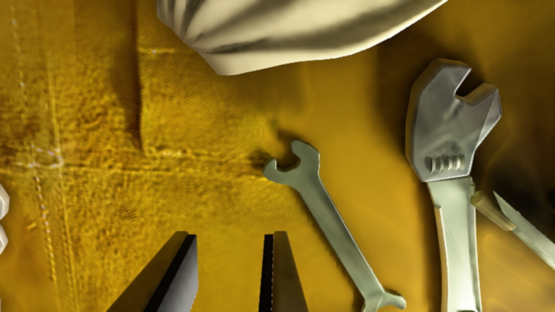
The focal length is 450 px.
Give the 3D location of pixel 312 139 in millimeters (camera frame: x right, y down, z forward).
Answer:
(16, -7, 204)

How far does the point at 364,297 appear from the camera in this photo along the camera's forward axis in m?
0.24

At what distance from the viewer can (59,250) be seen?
0.751 feet

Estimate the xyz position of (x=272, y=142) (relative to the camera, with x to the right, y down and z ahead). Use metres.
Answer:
(-0.002, -0.006, 0.204)

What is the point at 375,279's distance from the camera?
0.23m

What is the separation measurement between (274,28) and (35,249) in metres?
0.17

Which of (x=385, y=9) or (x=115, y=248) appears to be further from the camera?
(x=115, y=248)

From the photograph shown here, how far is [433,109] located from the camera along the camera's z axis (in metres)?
0.19

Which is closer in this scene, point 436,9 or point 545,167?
point 436,9

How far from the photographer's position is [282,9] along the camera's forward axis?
147mm

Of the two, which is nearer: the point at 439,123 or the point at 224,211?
the point at 439,123

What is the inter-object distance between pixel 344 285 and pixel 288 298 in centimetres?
14.2

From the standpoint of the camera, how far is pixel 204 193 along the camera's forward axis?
8.46 inches

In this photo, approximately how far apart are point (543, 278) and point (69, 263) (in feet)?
0.81

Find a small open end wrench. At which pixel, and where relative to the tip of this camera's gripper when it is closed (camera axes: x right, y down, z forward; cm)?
[343,244], offset (4.9, 0.7, 7.1)

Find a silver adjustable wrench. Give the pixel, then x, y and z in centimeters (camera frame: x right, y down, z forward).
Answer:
(468,119), at (8.0, -1.5, 18.8)

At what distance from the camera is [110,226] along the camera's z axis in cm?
22.2

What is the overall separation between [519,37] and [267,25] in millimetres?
109

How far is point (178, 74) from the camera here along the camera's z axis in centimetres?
19.0
